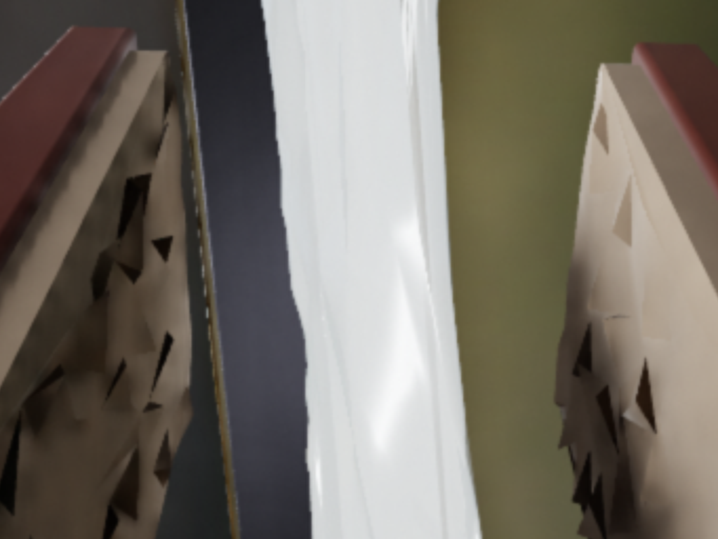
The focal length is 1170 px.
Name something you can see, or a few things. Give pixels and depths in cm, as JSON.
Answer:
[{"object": "white plastic bag", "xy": [382, 41], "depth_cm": 8.1}]

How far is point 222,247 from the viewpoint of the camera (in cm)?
24.8

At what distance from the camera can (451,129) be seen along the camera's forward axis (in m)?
0.090

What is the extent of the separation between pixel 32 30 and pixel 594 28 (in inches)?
5.91

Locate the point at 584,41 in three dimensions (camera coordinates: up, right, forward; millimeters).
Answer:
(18, 18, 91)

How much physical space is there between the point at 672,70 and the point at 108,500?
0.113 ft

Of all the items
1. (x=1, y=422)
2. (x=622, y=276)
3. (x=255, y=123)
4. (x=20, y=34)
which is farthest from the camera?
(x=255, y=123)

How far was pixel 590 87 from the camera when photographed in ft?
0.300

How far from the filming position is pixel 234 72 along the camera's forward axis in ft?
0.801

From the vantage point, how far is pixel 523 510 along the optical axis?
9.5 cm

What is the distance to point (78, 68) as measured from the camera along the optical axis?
0.188ft

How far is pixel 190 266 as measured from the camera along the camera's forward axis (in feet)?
0.812

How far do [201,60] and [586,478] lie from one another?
7.63 inches

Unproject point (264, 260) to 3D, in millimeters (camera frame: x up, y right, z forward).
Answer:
(2, -20, 250)

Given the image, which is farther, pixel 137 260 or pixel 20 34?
pixel 20 34

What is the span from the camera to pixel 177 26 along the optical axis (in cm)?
24.2

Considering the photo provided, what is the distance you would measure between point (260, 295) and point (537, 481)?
161mm

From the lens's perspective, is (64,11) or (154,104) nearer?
(154,104)
